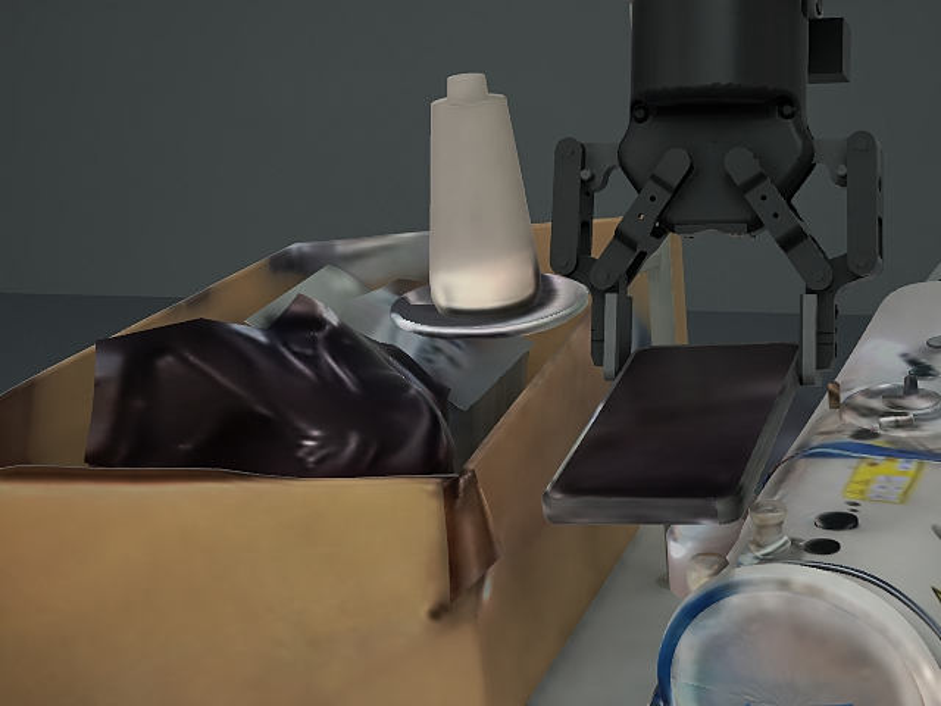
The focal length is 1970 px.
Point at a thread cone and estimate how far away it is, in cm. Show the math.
Location: (488, 274)
Opposite edges: (485, 79), (485, 319)
Apparent size = 319 - 79 = 240 px
Actual size ≈ 13.9 cm
Depth = focal length × actual size / apparent size = 1970 × 13.9 / 240 = 114.1 cm
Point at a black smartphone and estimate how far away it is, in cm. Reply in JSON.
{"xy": [640, 453], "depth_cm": 75.7}
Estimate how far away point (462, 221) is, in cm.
114.1
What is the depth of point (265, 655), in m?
1.154
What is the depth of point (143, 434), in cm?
122.4
